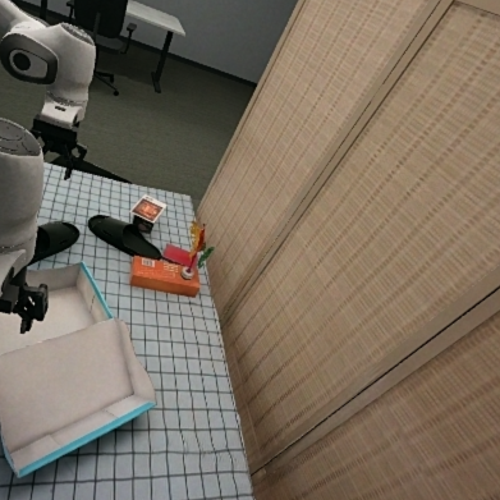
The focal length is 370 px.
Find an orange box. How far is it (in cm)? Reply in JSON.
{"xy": [152, 275], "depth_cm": 111.2}
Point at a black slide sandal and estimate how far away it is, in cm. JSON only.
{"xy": [127, 239], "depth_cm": 124.7}
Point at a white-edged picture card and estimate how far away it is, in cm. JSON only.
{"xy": [147, 211], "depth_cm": 127.5}
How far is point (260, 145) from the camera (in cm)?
123.7
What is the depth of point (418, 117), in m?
0.752
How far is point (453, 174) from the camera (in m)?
0.683
